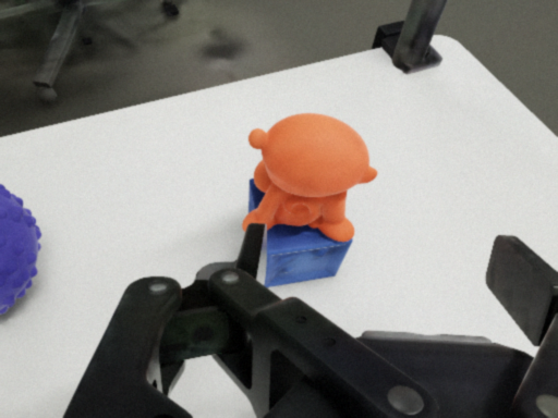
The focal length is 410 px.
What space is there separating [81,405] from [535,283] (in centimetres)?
12.7

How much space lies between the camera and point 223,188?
0.32 meters

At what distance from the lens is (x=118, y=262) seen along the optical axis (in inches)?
11.00

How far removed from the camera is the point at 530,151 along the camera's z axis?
365 millimetres

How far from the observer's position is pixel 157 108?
0.36m

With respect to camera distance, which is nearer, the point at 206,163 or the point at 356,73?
the point at 206,163

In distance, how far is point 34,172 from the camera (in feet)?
1.03

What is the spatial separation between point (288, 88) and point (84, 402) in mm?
349

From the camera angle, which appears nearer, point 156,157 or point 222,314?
point 222,314

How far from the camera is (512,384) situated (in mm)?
83

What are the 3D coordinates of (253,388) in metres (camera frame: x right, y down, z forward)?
(-0.006, 0.045, 0.102)

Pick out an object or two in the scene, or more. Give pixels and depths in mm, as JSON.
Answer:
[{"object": "orange toy", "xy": [305, 189], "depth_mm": 191}, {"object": "chair", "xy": [67, 22], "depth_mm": 1373}]

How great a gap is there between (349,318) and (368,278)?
0.03m

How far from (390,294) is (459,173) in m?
0.13

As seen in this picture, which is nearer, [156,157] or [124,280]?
[124,280]

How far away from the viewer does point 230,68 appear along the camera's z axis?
1513 mm

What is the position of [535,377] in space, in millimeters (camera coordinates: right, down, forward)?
(47, 31, 76)

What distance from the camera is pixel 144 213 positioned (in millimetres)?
302
